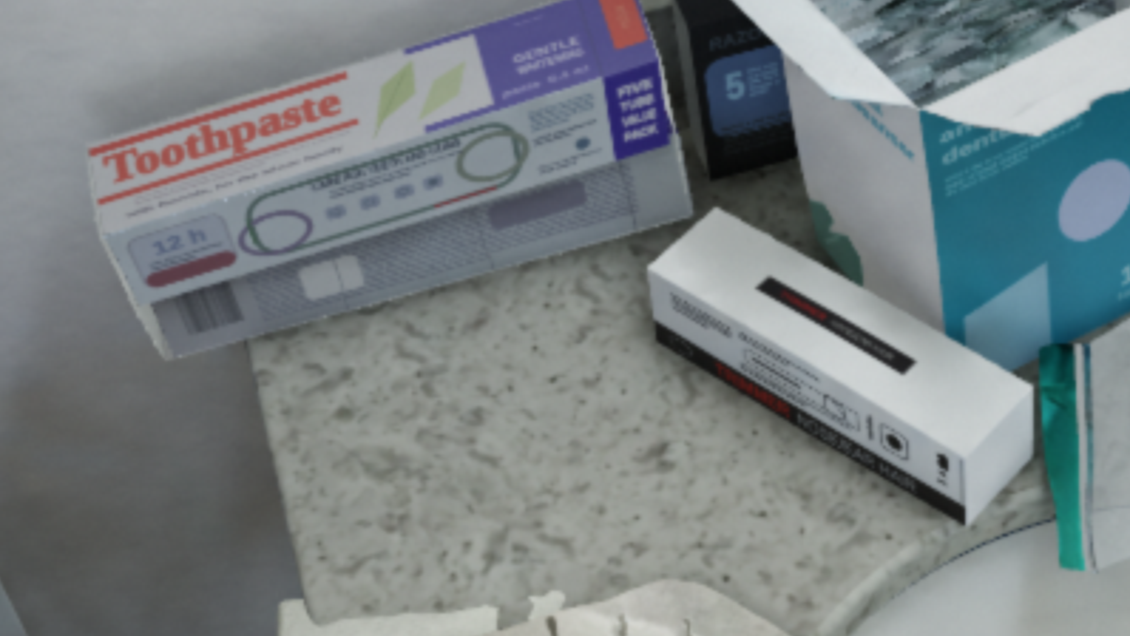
For my lab report, what is the width of the toothpaste box at pixel (450, 157)?
10.0 centimeters

How much does the long white box at pixel (912, 407) measure along its longest side?
16.0 centimeters

How wide does the long white box at pixel (912, 407) measure?
5.8 centimeters

Actual length of the toothpaste box at pixel (450, 157), please.
22.3 centimeters

